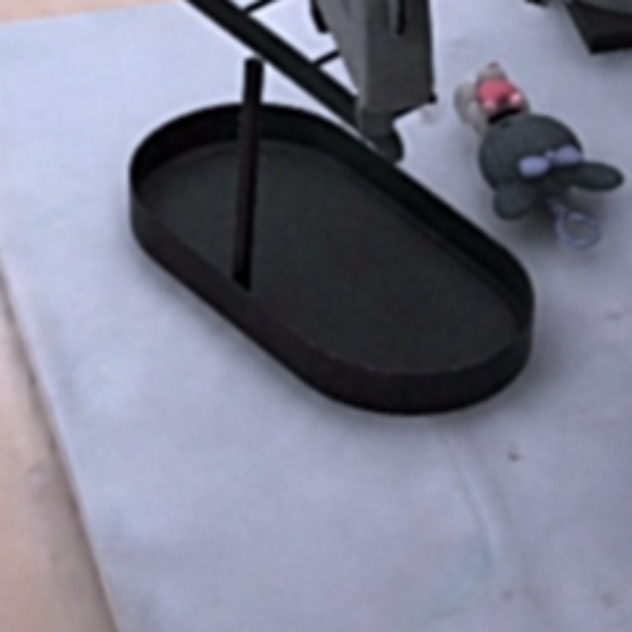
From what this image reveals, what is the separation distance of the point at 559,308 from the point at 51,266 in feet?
1.00

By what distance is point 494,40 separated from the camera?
8.624 feet

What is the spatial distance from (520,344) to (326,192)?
206 mm

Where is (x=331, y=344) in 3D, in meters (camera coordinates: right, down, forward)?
(0.009, 0.017, 2.378)

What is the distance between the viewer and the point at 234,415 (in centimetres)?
233.3

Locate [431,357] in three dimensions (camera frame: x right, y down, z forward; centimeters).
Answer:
(6.8, 2.5, 237.1)

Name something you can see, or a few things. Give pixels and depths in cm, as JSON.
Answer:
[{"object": "black holder", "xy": [326, 255], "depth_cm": 244.4}]

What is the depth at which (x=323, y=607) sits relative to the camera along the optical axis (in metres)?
2.21

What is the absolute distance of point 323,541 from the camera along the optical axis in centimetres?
225.0

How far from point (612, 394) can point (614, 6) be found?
1.211 feet

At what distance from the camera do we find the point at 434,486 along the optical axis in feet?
7.50

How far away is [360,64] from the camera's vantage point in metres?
1.99

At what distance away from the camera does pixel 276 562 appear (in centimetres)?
223.6

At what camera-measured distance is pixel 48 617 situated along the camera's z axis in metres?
2.23
